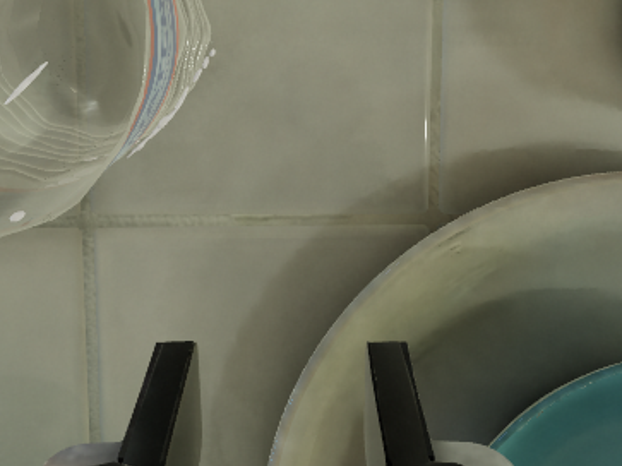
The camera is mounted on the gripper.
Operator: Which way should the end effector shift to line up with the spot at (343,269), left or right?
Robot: right
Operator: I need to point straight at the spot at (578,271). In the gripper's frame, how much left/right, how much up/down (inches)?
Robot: right: 3.5 in / down: 1.2 in
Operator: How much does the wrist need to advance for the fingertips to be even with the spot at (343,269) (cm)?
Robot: 11.5 cm
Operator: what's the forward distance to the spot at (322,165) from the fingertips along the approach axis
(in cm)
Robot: 12.0 cm
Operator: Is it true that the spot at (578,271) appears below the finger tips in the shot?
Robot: no
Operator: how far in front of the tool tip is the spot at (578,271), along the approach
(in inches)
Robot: 4.3 in
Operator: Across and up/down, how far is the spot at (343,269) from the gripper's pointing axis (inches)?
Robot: right: 0.6 in / down: 1.2 in
